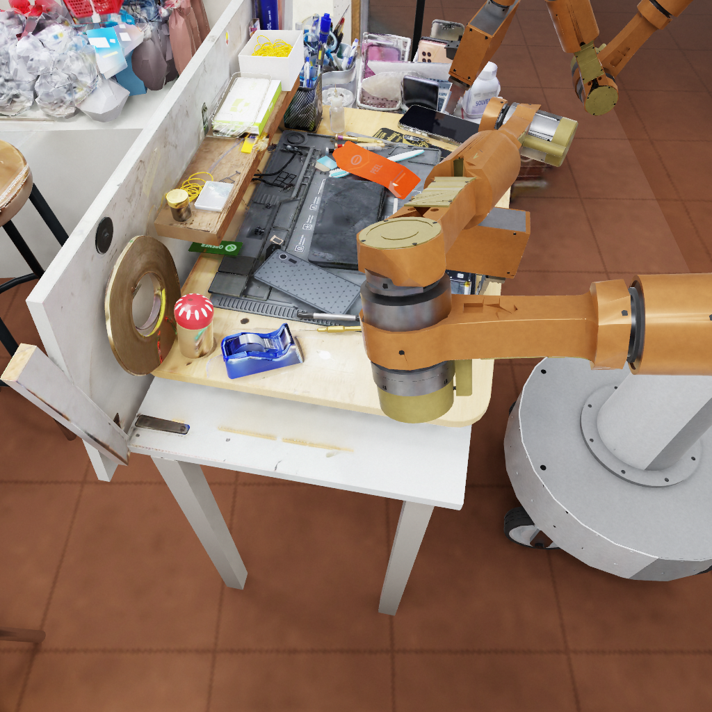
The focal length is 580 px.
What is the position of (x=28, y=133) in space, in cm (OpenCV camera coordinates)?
(-86.5, -58.9, 153.3)

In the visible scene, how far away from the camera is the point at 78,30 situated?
4.942 feet

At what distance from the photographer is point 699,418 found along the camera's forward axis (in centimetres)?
103.7

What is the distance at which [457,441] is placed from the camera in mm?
822

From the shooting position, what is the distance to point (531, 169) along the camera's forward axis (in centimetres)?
236.6

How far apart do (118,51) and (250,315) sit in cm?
101.4

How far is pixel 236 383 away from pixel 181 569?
0.83 meters

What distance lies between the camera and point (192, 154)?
0.88 meters

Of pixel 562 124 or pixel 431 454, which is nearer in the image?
pixel 562 124

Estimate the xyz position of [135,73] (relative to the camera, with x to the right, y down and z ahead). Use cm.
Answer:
(-60.4, -77.6, 159.2)

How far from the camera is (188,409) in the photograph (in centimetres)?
84.1

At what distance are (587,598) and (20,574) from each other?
1.36 meters

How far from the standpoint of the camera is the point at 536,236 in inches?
83.89

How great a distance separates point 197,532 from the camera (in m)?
1.07

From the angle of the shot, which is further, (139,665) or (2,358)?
(2,358)

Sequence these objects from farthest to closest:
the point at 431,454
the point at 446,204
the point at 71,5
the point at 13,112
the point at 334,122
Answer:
the point at 13,112
the point at 71,5
the point at 334,122
the point at 431,454
the point at 446,204

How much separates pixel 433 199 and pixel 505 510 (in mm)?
1249
